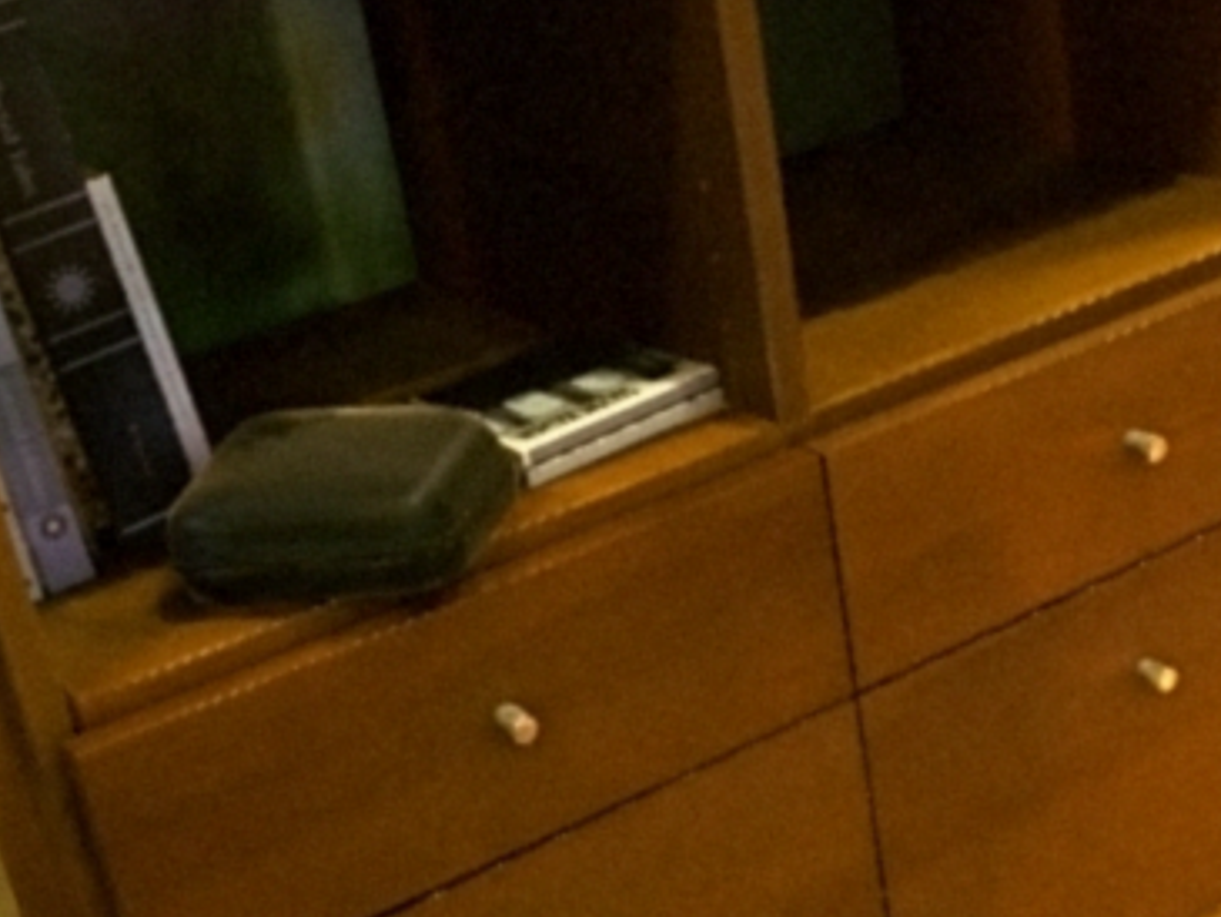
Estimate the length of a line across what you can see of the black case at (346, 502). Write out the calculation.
True size ~ 14.2 cm
Edges: (171, 514), (518, 491)
Size in the image = sqrt((518 - 171)**2 + (514 - 491)**2) = 348 px
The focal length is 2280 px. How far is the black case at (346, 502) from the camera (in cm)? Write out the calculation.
Depth = focal length * true size / size in the image = 2280 * 14.2 / 348 = 93.0 cm
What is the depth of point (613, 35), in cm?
100.2
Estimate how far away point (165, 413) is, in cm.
97.8
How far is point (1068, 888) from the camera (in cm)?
117.4
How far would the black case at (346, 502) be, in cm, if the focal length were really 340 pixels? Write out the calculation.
Depth = focal length * true size / size in the image = 340 * 14.2 / 348 = 13.9 cm
